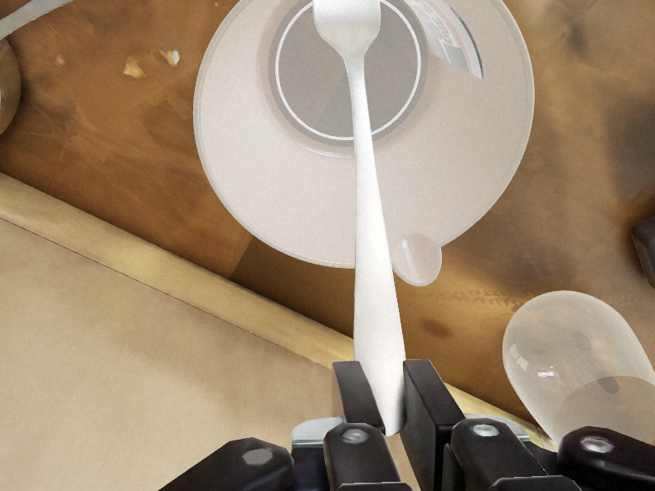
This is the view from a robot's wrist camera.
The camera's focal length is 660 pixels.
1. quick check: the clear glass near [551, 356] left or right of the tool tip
right
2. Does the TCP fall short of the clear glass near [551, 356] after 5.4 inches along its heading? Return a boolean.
true
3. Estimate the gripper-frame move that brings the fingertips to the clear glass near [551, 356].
right: 5.1 inches / down: 2.6 inches / forward: 7.5 inches
